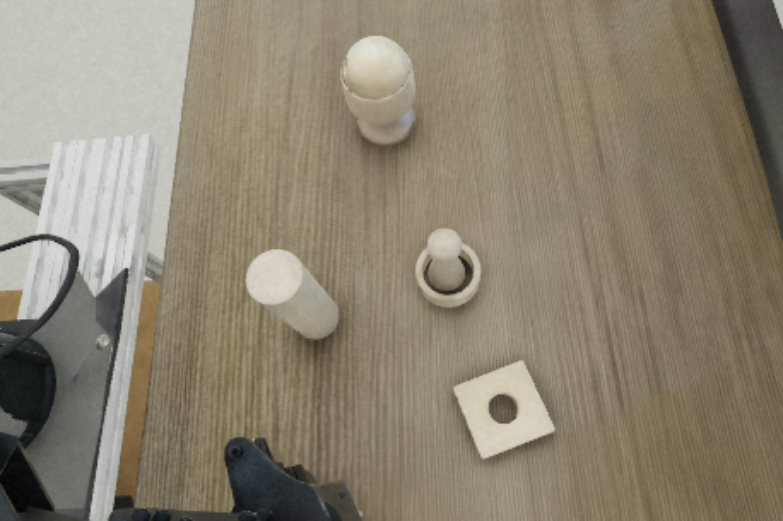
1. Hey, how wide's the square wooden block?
5 cm
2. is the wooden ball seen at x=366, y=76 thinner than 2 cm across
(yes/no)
no
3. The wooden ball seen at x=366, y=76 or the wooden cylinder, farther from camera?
the wooden ball
